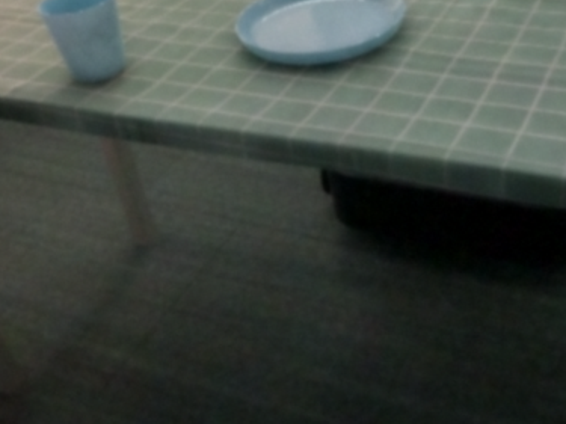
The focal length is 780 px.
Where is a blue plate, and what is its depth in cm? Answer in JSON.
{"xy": [298, 35], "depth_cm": 84.1}
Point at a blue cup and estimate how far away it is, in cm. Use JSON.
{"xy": [94, 36], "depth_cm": 77.5}
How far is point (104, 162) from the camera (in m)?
2.068
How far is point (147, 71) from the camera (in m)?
0.815
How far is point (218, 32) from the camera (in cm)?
87.6
